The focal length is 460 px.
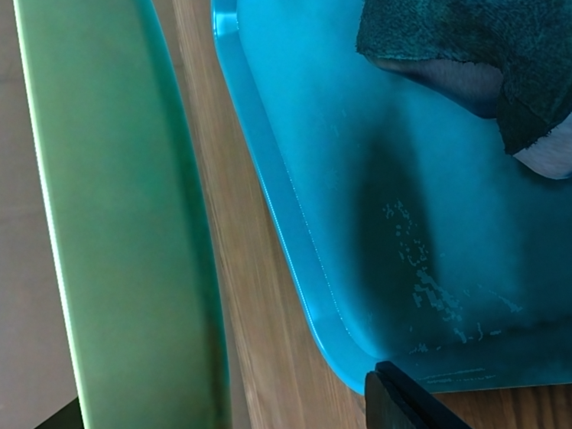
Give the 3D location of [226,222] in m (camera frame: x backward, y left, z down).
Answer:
(-0.472, 0.062, 0.008)

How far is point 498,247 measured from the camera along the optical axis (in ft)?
0.551

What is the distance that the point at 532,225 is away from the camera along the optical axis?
0.506 feet

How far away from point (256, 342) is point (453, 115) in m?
0.337

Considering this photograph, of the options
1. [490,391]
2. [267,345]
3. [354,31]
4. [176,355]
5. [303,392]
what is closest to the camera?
[176,355]

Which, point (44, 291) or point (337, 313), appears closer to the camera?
point (337, 313)

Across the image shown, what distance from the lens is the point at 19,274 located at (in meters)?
0.439

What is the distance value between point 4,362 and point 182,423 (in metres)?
0.466

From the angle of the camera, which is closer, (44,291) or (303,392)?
(303,392)

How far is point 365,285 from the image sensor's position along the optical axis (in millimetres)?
250

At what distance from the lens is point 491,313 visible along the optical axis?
17.6cm

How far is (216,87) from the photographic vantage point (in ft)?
1.391

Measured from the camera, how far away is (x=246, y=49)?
33.7 centimetres

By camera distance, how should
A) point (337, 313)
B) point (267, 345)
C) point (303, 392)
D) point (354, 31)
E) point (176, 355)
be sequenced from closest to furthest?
point (176, 355) < point (354, 31) < point (337, 313) < point (303, 392) < point (267, 345)

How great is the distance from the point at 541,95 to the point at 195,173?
3.61 inches

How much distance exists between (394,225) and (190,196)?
0.546 feet

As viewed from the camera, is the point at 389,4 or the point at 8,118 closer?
the point at 389,4

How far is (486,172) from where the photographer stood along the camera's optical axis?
16.6 centimetres

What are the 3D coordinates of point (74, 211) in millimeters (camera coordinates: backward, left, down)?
(-52, 25, 0)

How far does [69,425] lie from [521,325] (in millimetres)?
152

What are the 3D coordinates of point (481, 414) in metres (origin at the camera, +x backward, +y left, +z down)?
(-0.195, -0.081, 0.083)

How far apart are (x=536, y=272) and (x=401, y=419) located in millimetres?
107

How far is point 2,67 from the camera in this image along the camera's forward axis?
0.442 m
